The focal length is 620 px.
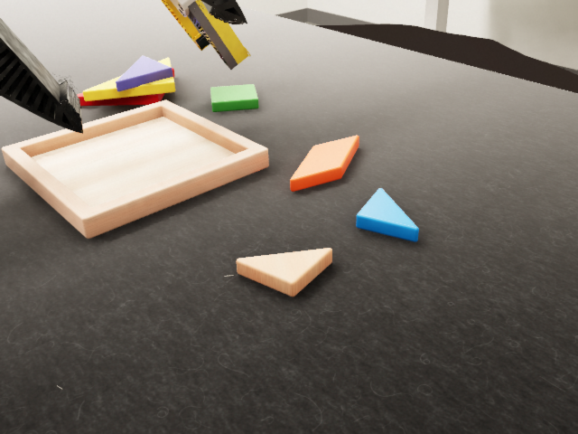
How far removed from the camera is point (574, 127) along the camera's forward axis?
0.423 meters

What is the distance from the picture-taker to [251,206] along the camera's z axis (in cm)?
34.3

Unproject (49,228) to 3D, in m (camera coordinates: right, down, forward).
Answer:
(-0.128, 0.006, 0.330)

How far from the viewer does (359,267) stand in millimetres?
291

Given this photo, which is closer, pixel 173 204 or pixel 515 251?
pixel 515 251

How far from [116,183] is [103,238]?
0.053 m

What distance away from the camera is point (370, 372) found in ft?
0.766

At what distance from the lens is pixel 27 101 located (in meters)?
0.213

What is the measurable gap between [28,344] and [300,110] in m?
0.276

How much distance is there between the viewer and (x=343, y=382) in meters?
0.229

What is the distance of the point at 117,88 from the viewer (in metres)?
0.462

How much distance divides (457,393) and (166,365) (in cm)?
11.0

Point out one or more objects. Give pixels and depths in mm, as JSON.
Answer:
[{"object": "wooden tray", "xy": [117, 176], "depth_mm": 371}]

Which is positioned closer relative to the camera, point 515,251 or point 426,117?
point 515,251

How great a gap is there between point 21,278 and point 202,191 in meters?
0.110

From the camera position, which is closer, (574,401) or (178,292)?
(574,401)

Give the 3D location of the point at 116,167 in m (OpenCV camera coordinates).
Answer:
(-0.106, -0.030, 0.381)

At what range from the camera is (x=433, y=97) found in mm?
482
